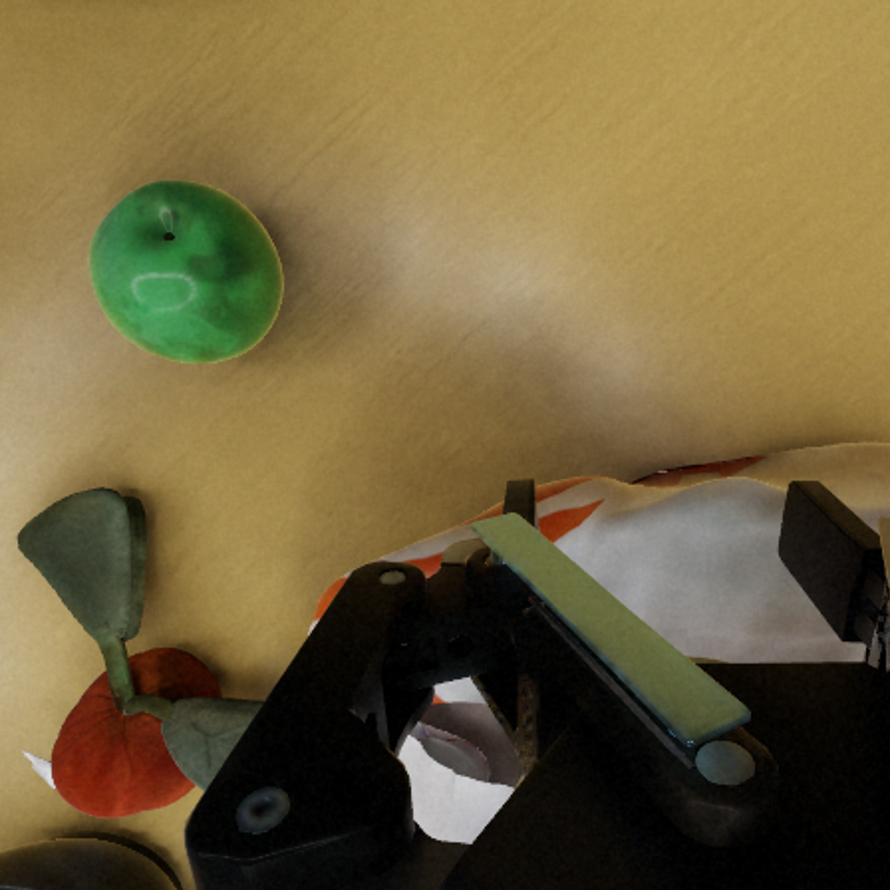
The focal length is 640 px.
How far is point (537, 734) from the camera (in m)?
0.099
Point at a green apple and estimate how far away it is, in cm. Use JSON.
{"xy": [211, 261], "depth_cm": 27.6}
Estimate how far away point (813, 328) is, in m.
0.356
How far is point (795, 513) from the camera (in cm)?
15.4
